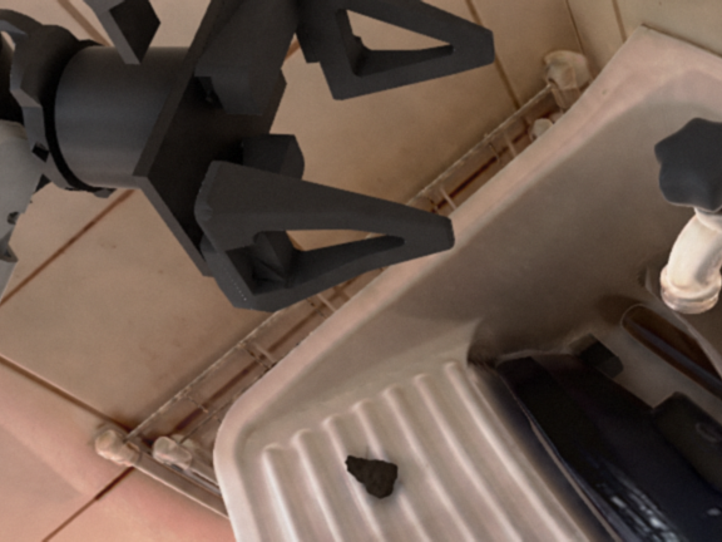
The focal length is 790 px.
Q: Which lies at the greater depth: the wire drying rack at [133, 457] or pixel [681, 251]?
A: The wire drying rack at [133, 457].
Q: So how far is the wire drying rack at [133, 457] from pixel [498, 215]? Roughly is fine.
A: 0.37 metres.
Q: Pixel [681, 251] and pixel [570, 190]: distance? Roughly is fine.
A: 0.31 metres.
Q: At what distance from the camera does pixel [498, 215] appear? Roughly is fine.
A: 0.57 metres.
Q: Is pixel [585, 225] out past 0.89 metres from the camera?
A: No.
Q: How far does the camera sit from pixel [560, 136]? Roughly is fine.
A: 0.56 metres.
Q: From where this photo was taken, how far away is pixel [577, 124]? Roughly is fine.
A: 0.56 metres.
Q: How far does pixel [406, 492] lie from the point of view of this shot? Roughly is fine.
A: 0.52 metres.
